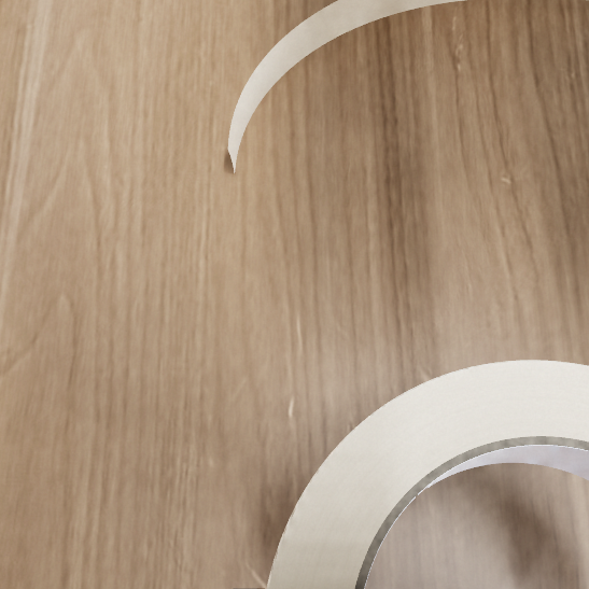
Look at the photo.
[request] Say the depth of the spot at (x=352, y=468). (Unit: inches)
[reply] That's 5.8 in.
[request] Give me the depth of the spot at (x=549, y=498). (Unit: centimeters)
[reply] Somewhere near 25.2 cm.
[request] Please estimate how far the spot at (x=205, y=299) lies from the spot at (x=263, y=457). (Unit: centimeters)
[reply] Somewhere around 6.6 cm.
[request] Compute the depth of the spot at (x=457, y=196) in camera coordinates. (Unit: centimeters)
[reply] Its depth is about 29.6 cm.
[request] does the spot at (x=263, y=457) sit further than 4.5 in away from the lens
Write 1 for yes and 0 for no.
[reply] 1
